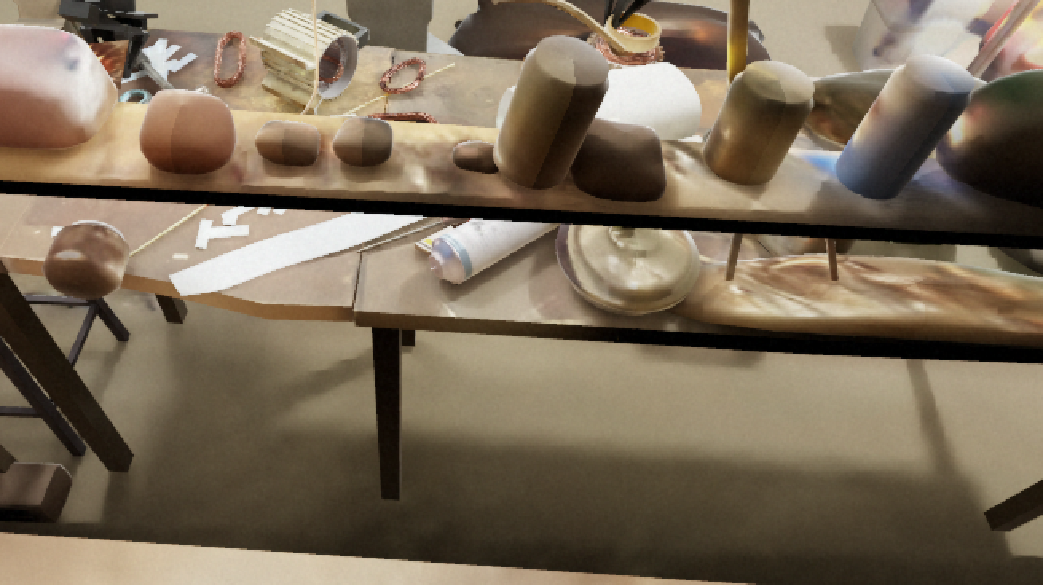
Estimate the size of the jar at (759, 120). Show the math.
Real size ~ 12.9 cm
Endpoints: (729, 181), (787, 64)
Size in the image = sqrt((787 - 729)**2 + (181 - 64)**2) = 131 px
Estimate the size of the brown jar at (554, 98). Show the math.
Real size ~ 15.1 cm
Endpoints: (515, 183), (582, 41)
Size in the image = sqrt((582 - 515)**2 + (183 - 41)**2) = 157 px
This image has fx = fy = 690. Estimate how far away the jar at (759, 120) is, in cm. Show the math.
Distance = focal length * real size / size in the image = 690 * 12.9 / 131 = 67.9 cm
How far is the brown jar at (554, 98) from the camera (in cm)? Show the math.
Distance = focal length * real size / size in the image = 690 * 15.1 / 157 = 66.4 cm
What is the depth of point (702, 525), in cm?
152.5
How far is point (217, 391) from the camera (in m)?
1.650
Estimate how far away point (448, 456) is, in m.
1.586
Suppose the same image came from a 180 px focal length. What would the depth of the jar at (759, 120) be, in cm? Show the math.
Distance = focal length * real size / size in the image = 180 * 12.9 / 131 = 17.7 cm
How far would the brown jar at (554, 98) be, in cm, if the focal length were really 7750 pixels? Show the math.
Distance = focal length * real size / size in the image = 7750 * 15.1 / 157 = 745.4 cm
